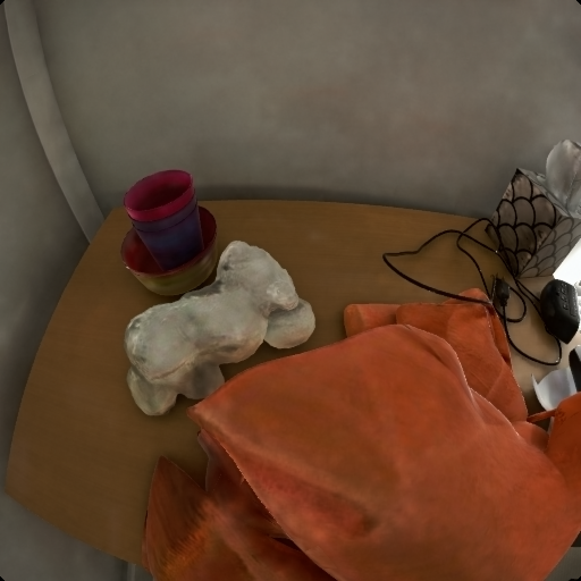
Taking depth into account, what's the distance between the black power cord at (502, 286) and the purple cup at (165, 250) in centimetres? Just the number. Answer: 41.4
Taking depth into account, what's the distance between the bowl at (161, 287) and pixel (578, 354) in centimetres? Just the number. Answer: 50.2
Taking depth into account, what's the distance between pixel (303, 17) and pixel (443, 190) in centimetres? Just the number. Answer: 33.4
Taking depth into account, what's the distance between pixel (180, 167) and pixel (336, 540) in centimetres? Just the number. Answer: 48.8
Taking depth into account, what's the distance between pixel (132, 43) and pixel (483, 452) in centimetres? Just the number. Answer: 54.5
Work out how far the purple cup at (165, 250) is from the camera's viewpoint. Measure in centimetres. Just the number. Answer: 26.8
